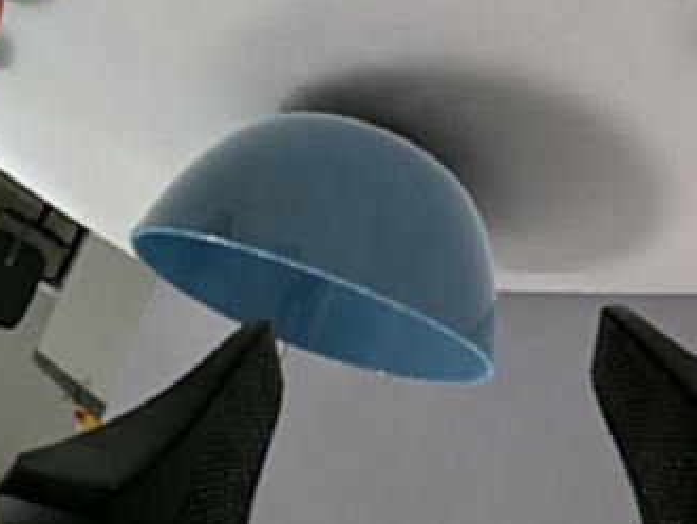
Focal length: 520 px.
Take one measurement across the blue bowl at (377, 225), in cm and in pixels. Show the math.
Physical span ~ 14.8 cm
Opposite edges: (171, 182), (496, 291)
Apparent span = sqrt((496 - 171)**2 + (291 - 182)**2) = 343 px
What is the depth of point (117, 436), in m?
0.07
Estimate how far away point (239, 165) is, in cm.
20.1
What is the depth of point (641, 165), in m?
0.23
